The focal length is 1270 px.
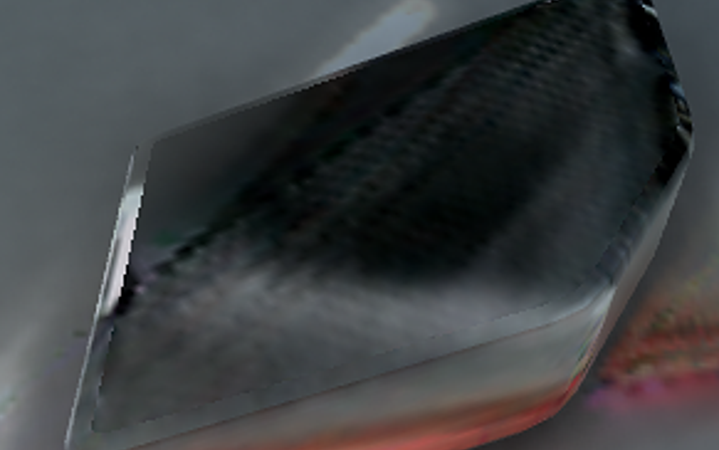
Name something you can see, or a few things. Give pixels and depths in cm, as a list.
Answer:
- dark angular block (403, 330): 14.9 cm

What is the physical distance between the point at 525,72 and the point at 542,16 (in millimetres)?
15

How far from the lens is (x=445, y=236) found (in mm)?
160

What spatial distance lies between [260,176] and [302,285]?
19mm

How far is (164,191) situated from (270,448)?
0.122 feet

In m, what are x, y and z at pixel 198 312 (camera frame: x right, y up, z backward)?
(-0.019, -0.010, -0.148)

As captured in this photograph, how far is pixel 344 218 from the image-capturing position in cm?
16.1

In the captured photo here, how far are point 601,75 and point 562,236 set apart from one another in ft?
0.113

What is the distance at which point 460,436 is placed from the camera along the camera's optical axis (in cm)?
16.1

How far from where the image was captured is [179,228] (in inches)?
6.17

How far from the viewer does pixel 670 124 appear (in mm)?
179

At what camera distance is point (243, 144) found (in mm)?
169

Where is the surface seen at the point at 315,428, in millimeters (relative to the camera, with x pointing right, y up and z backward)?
(-5, -23, -146)

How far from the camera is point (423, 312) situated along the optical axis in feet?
0.495

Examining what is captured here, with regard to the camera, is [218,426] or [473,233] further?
[473,233]

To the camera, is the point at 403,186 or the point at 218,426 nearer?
the point at 218,426

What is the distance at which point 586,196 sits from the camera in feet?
0.550
